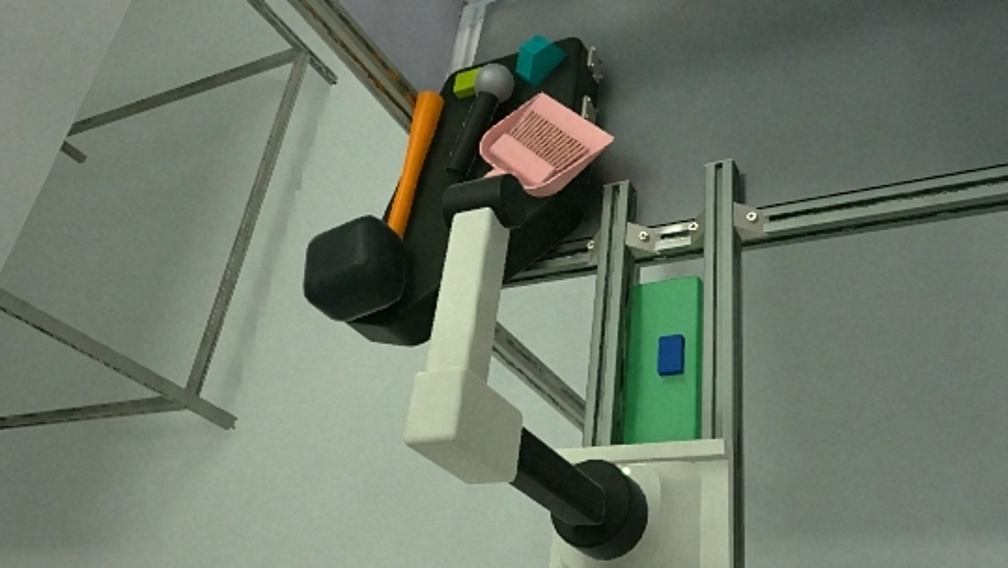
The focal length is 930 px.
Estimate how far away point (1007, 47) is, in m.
0.898
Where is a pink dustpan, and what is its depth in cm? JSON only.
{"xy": [594, 141], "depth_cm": 101.1}
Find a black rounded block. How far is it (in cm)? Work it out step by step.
Location: (357, 271)
Endpoints: (302, 288), (404, 250)
Span in the image = √((404 − 302)² + (288 − 250)²) = 109 px
True span ≈ 11.7 cm
Distance from the camera = focal length × true span / span in the image = 930 × 11.7 / 109 = 99.8 cm
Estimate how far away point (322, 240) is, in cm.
102.5
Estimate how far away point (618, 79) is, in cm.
114.1
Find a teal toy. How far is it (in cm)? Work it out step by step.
Location: (538, 51)
Endpoints: (519, 75), (551, 43)
Span in the image = √((551 − 519)² + (75 − 43)²) = 45 px
True span ≈ 5.5 cm
Distance from the camera = focal length × true span / span in the image = 930 × 5.5 / 45 = 113.7 cm
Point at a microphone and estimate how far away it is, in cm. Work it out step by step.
Location: (482, 109)
Endpoints: (461, 179), (500, 65)
Span in the image = √((500 − 461)² + (179 − 65)²) = 120 px
True span ≈ 14.3 cm
Distance from the camera = focal length × true span / span in the image = 930 × 14.3 / 120 = 110.8 cm
